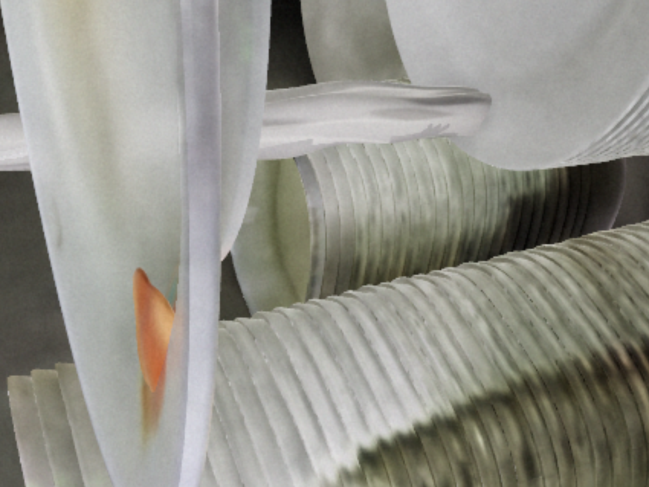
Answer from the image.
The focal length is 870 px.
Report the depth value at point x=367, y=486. 0.288 metres
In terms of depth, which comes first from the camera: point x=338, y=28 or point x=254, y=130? Point x=254, y=130
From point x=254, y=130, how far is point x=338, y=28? 0.598 metres
